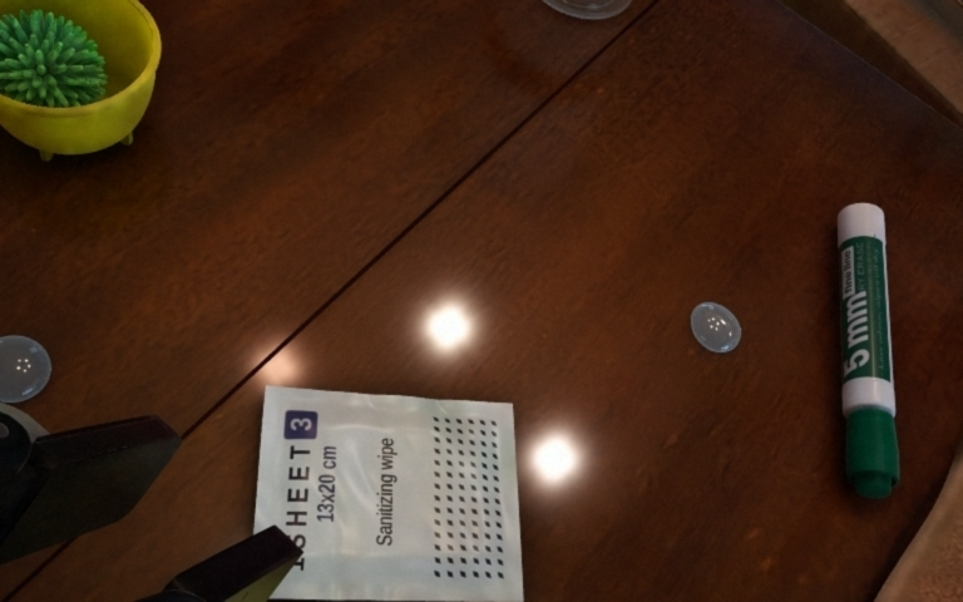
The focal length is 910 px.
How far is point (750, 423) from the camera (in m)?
0.321
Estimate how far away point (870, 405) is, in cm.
31.8
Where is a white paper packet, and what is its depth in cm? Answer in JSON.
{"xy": [340, 468], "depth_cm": 27.1}
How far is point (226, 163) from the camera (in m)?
0.322
